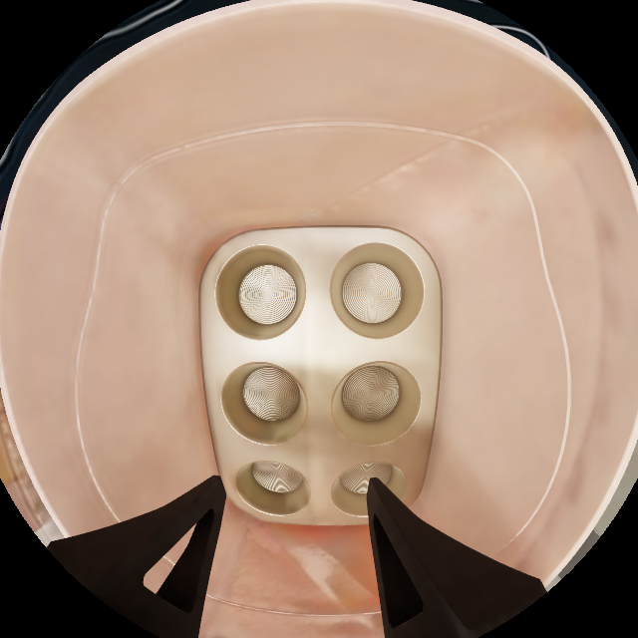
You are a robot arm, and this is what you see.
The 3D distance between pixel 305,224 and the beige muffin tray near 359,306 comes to 3 inches.
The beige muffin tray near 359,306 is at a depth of 7 inches.
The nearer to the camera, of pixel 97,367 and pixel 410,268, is pixel 97,367.
